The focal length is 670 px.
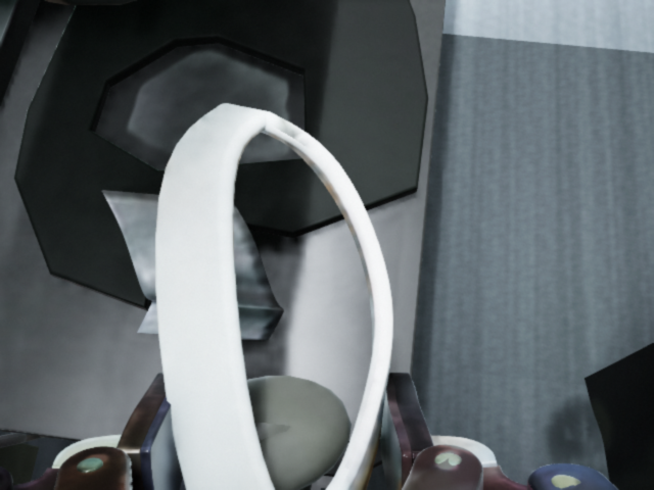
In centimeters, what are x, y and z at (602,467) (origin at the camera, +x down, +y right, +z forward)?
(33.1, 41.0, 100.3)

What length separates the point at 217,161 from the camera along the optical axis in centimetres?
13.8

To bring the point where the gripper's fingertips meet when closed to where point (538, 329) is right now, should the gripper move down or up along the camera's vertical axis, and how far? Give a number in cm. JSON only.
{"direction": "down", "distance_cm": 9.6}

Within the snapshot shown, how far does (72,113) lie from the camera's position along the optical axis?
231mm

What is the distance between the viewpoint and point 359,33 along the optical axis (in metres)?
0.24

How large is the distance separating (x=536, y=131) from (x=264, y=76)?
1061mm

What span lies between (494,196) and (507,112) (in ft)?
0.57

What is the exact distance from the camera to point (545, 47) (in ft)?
4.21

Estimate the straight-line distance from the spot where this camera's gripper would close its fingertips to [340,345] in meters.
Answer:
0.04

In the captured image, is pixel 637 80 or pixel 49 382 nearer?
pixel 49 382

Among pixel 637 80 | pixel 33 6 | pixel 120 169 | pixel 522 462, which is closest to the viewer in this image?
pixel 120 169

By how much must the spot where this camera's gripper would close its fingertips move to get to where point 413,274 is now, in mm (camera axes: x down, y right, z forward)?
(-30, 38, 50)

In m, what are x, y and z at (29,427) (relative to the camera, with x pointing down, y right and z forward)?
(0.053, -0.087, 0.198)

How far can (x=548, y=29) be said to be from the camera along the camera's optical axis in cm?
130.1

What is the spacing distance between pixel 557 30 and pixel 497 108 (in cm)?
22.3

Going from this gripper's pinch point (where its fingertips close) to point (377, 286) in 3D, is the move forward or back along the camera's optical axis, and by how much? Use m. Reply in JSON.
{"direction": "back", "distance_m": 0.018}

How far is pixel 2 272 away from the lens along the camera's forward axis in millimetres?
215

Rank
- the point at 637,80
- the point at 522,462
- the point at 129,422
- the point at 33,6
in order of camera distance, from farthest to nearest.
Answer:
the point at 637,80 > the point at 522,462 > the point at 33,6 > the point at 129,422

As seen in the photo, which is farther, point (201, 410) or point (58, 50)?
point (58, 50)

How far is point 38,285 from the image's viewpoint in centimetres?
21.4

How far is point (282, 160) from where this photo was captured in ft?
0.74

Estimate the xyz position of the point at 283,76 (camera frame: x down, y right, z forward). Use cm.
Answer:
(-6.1, -1.6, 24.4)

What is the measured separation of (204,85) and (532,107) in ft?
3.59

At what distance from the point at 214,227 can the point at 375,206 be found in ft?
0.31

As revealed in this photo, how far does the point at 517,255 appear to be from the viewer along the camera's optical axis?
1126 mm

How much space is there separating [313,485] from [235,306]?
3.008 feet
